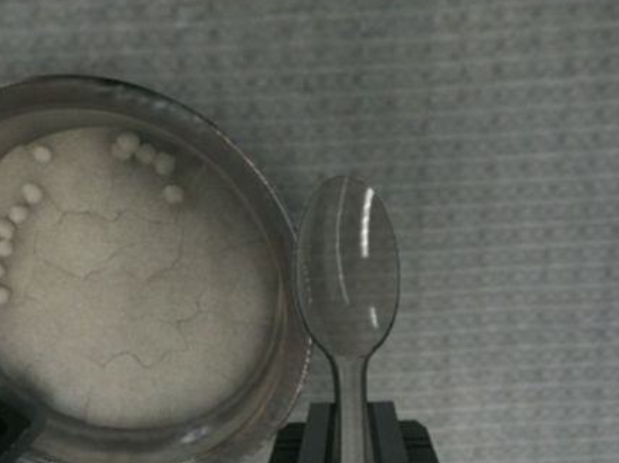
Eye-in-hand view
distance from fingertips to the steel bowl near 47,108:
5 inches
